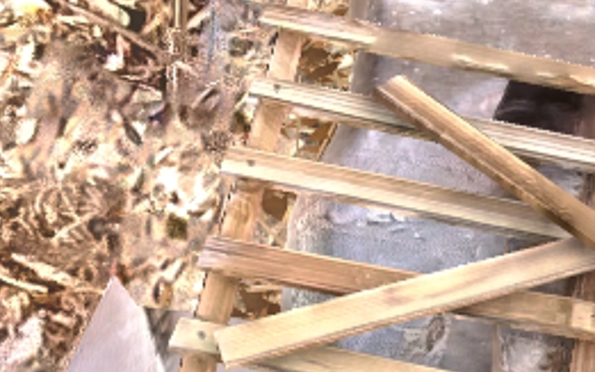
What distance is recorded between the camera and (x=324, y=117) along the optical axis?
952 millimetres

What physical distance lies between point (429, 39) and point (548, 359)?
0.29 metres

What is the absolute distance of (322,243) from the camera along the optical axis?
1.02m

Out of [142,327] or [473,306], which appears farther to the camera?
[142,327]

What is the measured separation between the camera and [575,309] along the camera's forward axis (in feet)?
2.72

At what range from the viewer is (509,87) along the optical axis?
1046 mm

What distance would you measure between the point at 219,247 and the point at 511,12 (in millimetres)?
444

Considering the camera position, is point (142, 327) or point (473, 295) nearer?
point (473, 295)

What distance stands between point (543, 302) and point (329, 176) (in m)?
0.18

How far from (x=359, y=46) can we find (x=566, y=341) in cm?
30.0

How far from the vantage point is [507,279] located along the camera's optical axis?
2.742ft

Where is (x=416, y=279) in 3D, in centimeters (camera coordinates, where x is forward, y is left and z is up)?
(83.6, -7.7, -6.1)

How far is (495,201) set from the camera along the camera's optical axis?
895 mm

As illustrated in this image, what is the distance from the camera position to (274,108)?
37.78 inches

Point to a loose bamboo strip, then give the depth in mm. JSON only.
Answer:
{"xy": [251, 348], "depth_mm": 799}

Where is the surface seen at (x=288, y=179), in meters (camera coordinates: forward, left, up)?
(0.906, 0.006, 0.005)

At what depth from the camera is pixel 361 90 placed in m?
1.13
